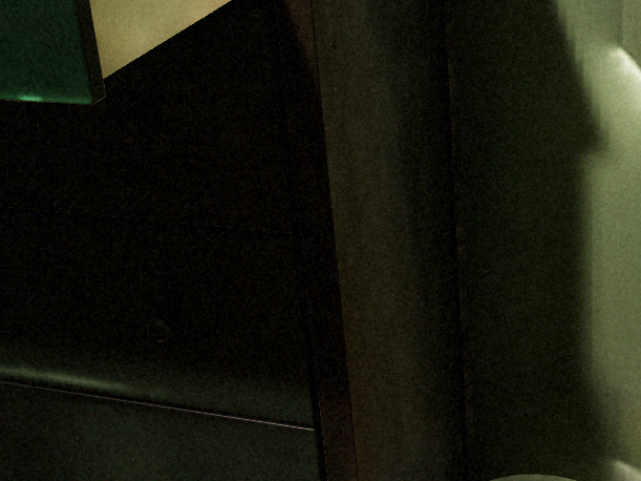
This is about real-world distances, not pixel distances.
The direct distance between the spot at column 103, row 200 and the spot at column 180, row 58 works out to 18 cm.
Taking depth into account, the spot at column 466, row 292 and the spot at column 474, row 2 are 37 cm apart.
The spot at column 634, row 254 lies at roughly 147 cm from the camera.
The 3D distance between the spot at column 39, row 312 and the spot at column 449, row 146 comes to 51 cm.
The depth at the spot at column 474, row 2 is 140 cm.
The camera is separated from the spot at column 449, row 146 by 142 cm.
